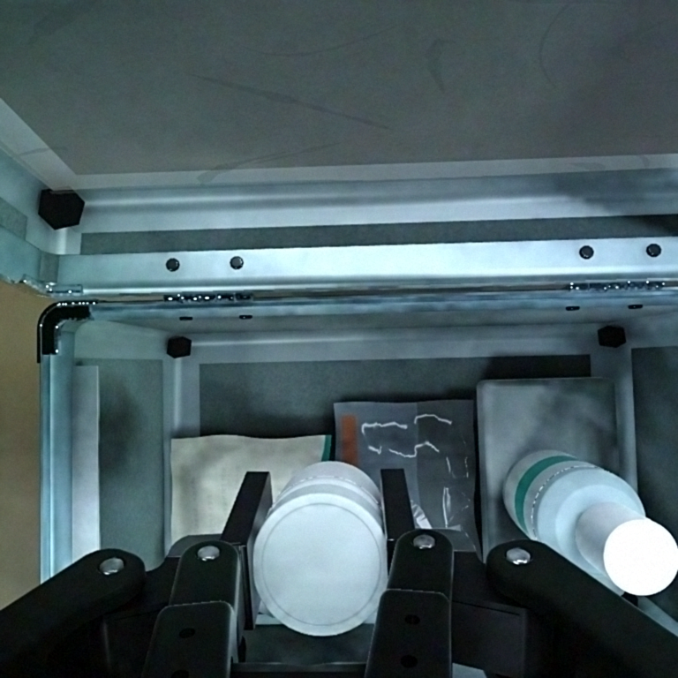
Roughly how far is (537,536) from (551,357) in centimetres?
10.8

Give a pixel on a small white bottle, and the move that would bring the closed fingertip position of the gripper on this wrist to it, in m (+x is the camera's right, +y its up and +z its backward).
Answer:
[333,583], offset (0.002, -0.009, 0.032)

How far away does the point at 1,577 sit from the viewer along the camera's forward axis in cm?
31.3

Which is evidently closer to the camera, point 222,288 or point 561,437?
point 222,288

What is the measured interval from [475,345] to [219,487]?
15.0 centimetres

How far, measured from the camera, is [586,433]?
279 mm

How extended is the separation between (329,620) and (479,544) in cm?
19.0

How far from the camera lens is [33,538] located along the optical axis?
0.313m

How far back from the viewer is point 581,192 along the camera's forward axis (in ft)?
0.611

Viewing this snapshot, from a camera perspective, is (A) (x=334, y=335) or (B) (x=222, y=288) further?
(A) (x=334, y=335)

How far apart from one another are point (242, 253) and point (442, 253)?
0.065 meters

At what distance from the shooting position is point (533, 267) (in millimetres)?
182

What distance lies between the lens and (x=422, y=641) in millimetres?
84

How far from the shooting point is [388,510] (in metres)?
0.137

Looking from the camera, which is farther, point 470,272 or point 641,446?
point 641,446

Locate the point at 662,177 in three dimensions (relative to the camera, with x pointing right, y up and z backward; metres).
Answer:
(0.104, 0.052, -0.183)

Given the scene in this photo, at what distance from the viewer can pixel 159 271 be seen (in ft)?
0.613

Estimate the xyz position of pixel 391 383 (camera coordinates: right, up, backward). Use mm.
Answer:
(28, -24, -306)
